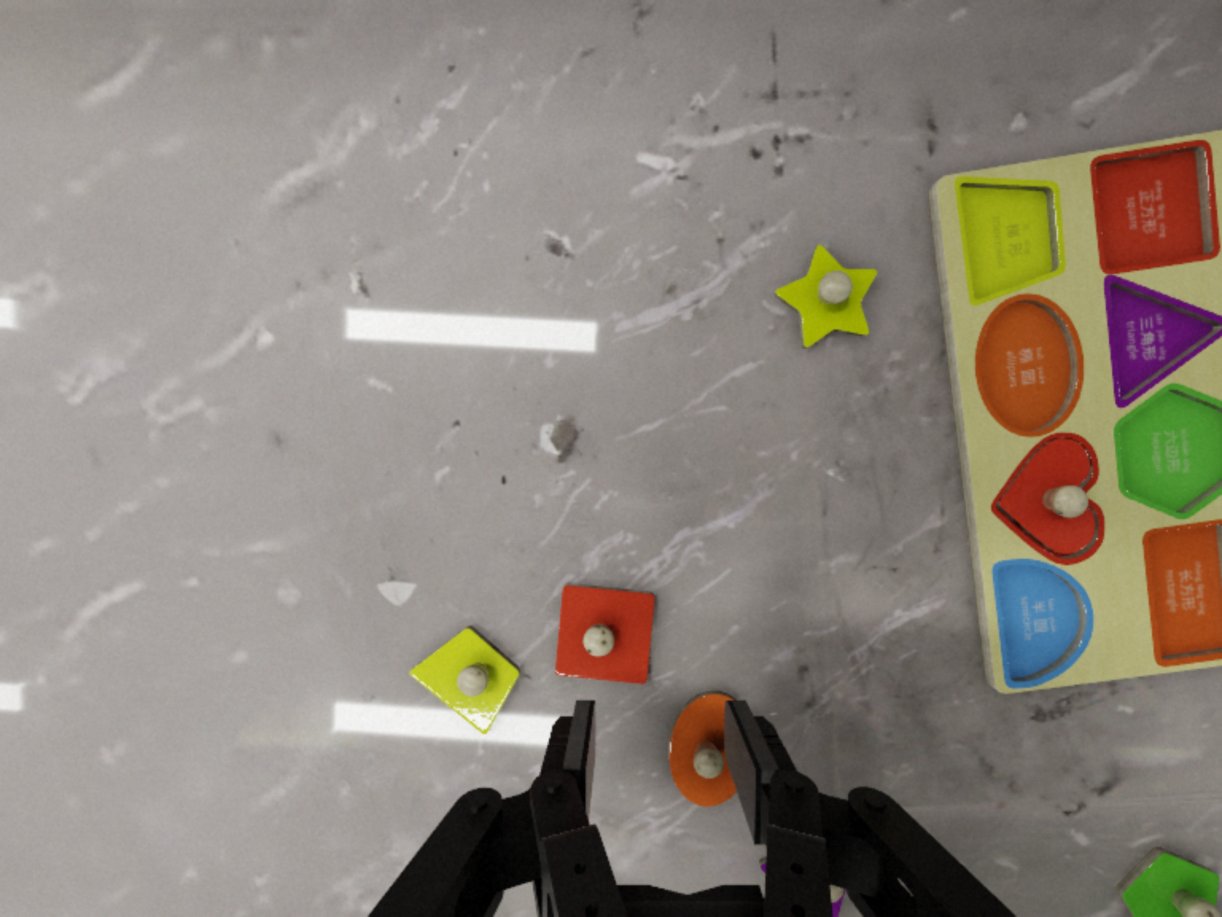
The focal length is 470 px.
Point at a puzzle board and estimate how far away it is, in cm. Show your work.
Position in the image: (1214, 384)
Opposite edges: (1153, 140), (1216, 666)
Apparent size = sqrt((1216 - 1153)^2 + (666 - 140)^2) = 530 px
True size ≈ 22.7 cm
Distance from the camera = focal length * true size / apparent size = 470 * 22.7 / 530 = 20.1 cm
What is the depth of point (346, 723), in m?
0.220
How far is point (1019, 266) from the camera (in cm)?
20.0
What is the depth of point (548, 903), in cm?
9.9
